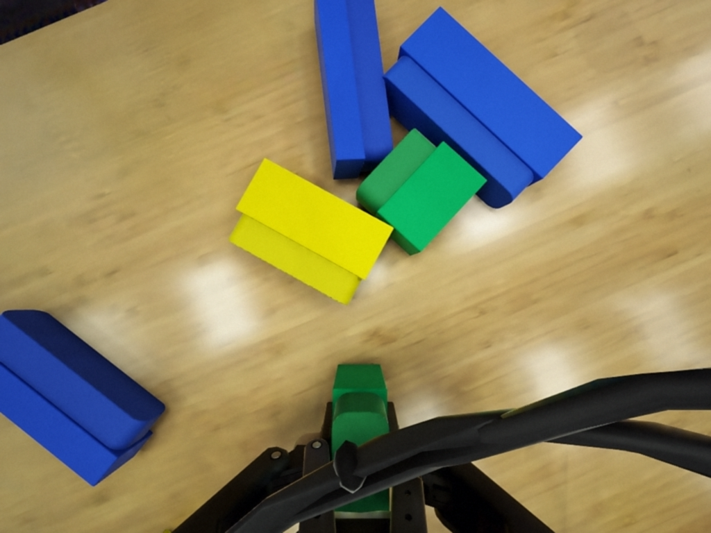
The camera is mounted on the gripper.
The actual distance between point (619, 71) and the yellow block at (293, 243) is close to 0.284 metres.
Of the two, the yellow block at (293, 243) and point (304, 416), the farther is point (304, 416).
The direct distance between the long blue toy block at (46, 376) and point (304, 416) works out to 0.167 metres.
Comparing the long blue toy block at (46, 376) and point (643, 336), the smaller distance from the camera belongs to the long blue toy block at (46, 376).
Of point (389, 175) and point (619, 71), the one sitting further away is point (619, 71).
